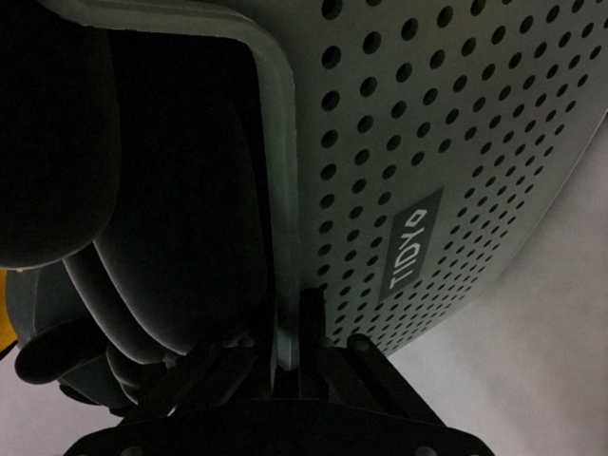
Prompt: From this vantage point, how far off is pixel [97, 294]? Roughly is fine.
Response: 0.15 m.

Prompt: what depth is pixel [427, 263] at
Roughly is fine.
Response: 0.21 m.

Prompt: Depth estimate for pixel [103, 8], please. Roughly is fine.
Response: 0.07 m.

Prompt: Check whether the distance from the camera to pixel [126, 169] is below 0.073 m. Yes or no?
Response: No.

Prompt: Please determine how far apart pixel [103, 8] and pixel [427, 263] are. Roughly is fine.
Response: 0.16 m.

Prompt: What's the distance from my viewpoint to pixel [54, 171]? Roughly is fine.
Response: 0.08 m.

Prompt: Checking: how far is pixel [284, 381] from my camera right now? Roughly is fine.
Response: 0.18 m.

